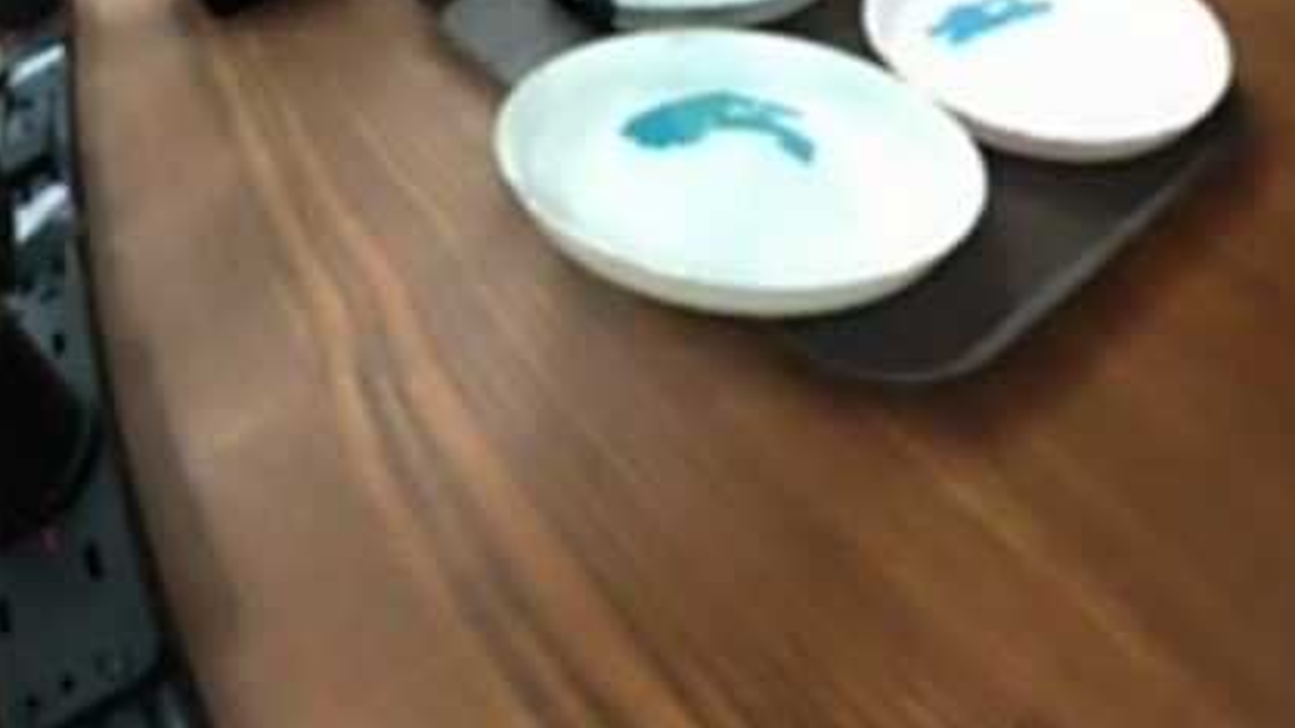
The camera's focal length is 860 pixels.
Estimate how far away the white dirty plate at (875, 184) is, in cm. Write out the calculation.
Real size ≈ 18.1 cm
Edges: (499, 124), (975, 219)
Apparent size = √((975 − 499)² + (219 − 124)²) = 485 px
Distance from the camera = focal length × real size / apparent size = 860 × 18.1 / 485 = 32.1 cm
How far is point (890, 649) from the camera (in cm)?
21.8
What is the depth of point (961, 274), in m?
0.31
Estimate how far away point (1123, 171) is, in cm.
35.5
